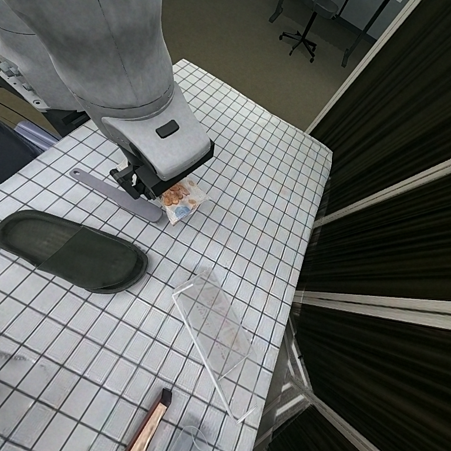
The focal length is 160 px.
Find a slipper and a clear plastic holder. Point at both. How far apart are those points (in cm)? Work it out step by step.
Slipper: at (82, 248), depth ≈ 28.8 cm
Clear plastic holder: at (210, 307), depth ≈ 27.1 cm
Offset across the image ≈ 25.2 cm
Depth offset = 28.8 - 27.1 = 1.7 cm
Total distance = sqrt(offset across the image^2 + depth offset^2) = sqrt(25.2^2 + 1.7^2) = 25.3 cm
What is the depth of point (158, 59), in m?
0.119
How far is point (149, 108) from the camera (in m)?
0.135
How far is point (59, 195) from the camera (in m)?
0.362
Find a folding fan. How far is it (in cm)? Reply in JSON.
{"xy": [147, 433], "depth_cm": 25.4}
